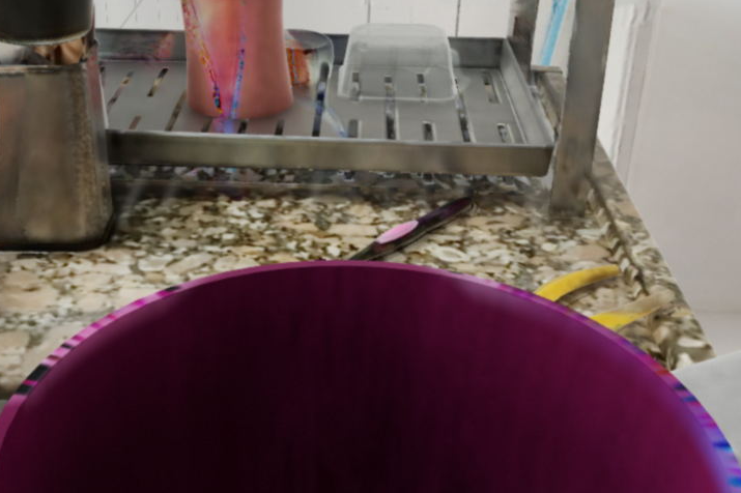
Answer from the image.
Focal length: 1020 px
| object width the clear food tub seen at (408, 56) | 3.6 inches. |
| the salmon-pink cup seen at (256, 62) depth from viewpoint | 32.1 inches. |
